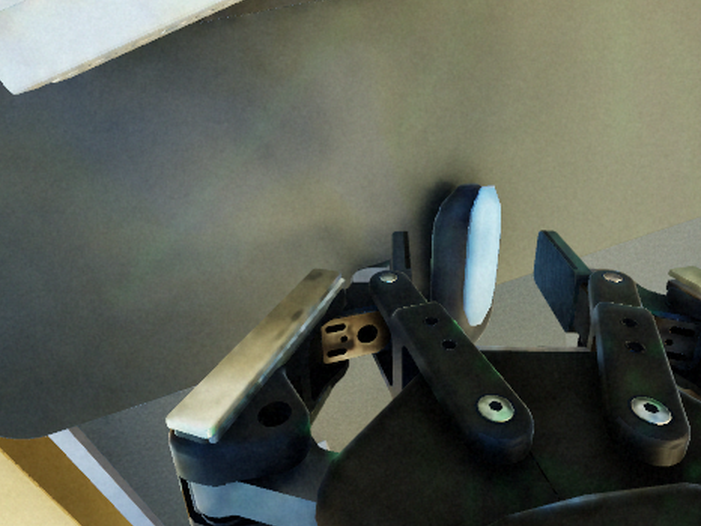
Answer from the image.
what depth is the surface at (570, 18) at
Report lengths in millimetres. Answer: roughly 174 mm
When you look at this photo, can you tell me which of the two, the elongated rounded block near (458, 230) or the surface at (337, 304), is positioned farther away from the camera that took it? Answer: the elongated rounded block near (458, 230)
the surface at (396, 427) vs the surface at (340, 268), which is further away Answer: the surface at (340, 268)
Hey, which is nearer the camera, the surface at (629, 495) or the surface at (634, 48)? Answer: the surface at (629, 495)
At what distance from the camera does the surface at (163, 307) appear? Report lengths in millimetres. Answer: roughly 204 mm
